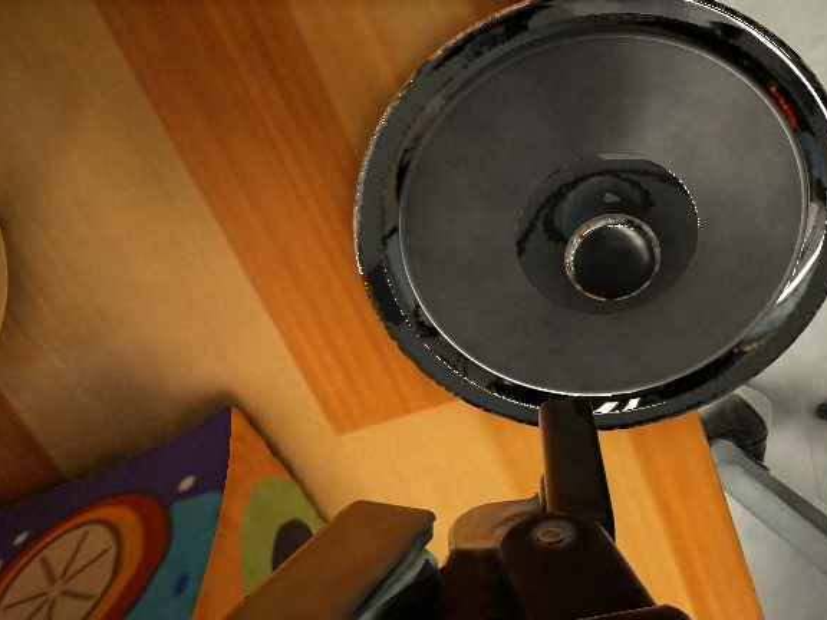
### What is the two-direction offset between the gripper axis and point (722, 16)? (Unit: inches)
It's 0.3 in right and 2.3 in up.

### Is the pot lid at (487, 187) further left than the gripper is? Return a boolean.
true

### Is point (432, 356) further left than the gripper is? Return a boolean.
true

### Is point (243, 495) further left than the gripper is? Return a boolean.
true

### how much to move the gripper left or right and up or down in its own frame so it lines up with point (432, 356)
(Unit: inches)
It's 1.8 in left and 0.5 in down in the gripper's frame.

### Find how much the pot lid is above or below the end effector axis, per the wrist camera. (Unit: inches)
That's 1.0 in up, gripper frame.

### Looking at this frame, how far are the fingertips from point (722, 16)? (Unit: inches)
Roughly 3.1 in.

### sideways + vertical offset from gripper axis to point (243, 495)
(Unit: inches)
To center point (243, 495) on the tool axis, the gripper moves 3.2 in left and 1.3 in down.

